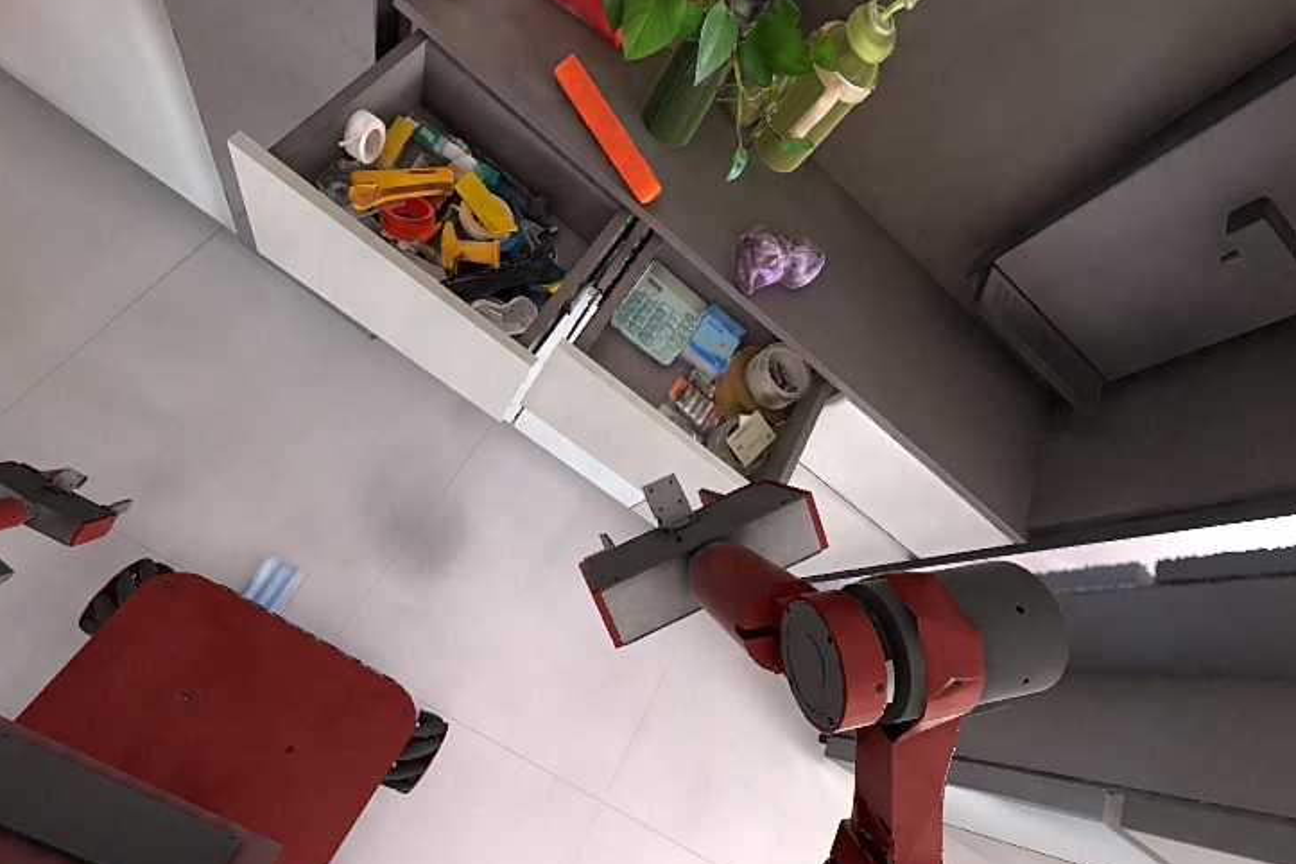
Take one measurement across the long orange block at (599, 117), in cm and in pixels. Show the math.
Physical size ≈ 21.2 cm
Endpoints: (562, 62), (654, 198)
Apparent size = √((654 - 562)² + (198 - 62)²) = 164 px
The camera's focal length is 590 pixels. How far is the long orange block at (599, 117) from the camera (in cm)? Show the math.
Distance from the camera = focal length · physical size / apparent size = 590 · 21.2 / 164 = 76.3 cm
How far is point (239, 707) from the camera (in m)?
1.051
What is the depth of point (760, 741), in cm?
185.1
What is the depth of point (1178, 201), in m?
0.768
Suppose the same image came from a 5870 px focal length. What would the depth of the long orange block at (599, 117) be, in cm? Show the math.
Distance from the camera = focal length · physical size / apparent size = 5870 · 21.2 / 164 = 758.8 cm
